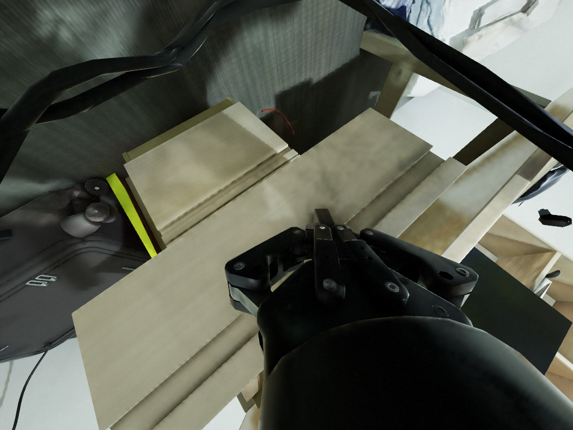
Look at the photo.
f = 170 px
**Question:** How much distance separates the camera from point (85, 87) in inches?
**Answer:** About 15.8 inches

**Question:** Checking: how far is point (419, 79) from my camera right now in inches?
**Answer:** About 35.7 inches

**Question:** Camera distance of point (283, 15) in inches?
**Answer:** About 21.9 inches

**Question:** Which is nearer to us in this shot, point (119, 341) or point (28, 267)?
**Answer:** Point (119, 341)

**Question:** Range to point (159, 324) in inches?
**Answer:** About 5.7 inches

